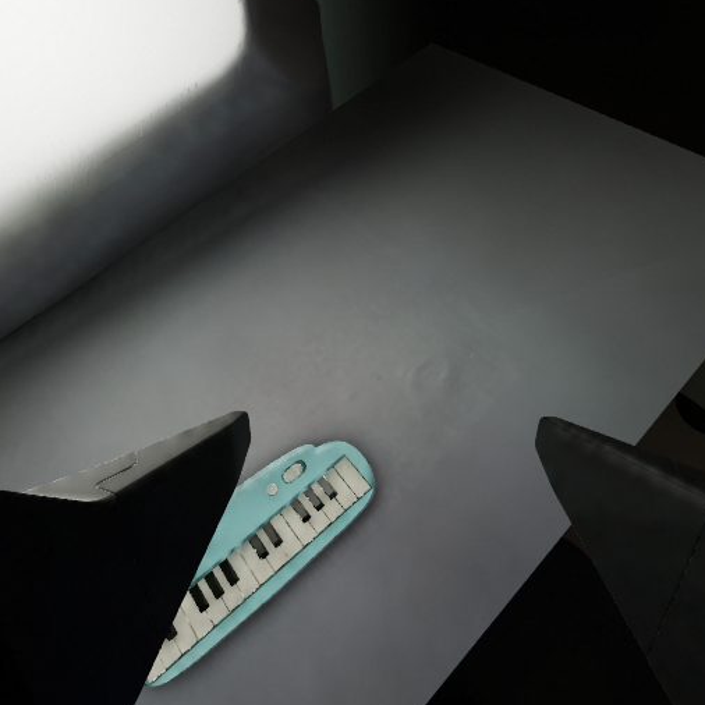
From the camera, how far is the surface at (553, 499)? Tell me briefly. 30.8 centimeters from the camera.
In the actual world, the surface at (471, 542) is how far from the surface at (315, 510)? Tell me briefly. Roughly 13.7 centimeters in a straight line.
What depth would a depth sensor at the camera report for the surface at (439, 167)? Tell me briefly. I'd say 52.0 centimeters.
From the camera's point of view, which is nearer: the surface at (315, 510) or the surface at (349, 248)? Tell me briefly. It looks like the surface at (315, 510) is nearer.
